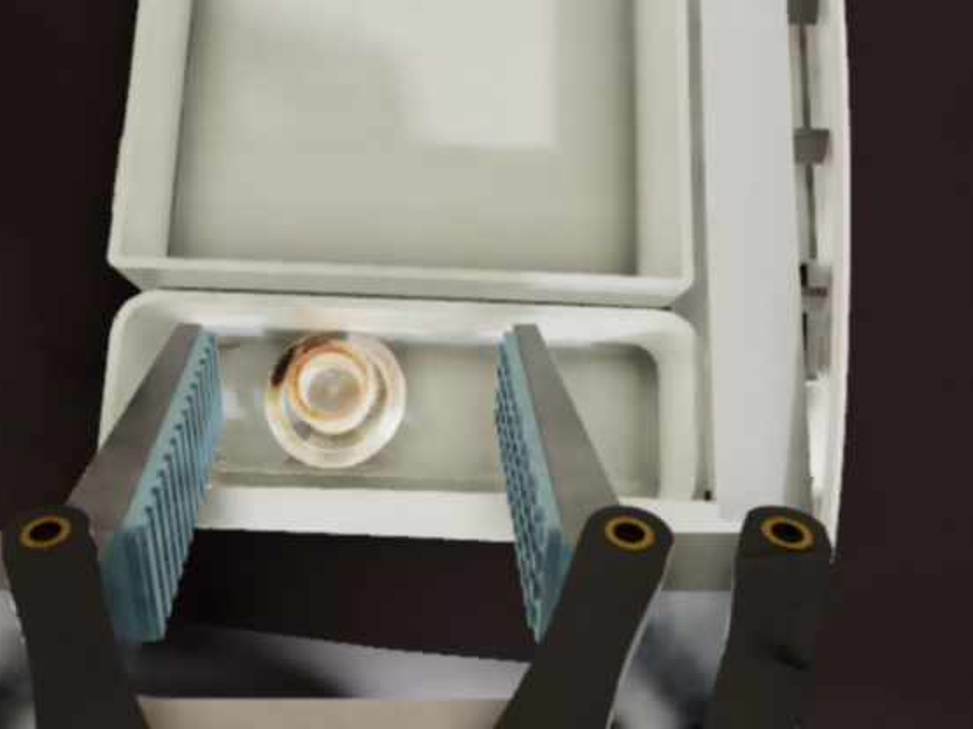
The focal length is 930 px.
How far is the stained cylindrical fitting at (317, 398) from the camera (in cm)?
21.3
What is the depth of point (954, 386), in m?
0.268
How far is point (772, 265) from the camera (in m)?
0.189
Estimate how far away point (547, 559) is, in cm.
13.2
